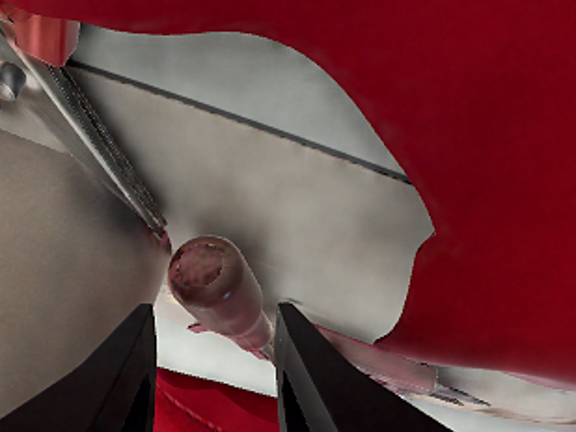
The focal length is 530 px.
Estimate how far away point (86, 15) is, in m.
0.071
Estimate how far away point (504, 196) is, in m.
0.069
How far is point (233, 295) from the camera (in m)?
0.133
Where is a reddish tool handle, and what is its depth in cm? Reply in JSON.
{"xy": [198, 270], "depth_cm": 13.4}
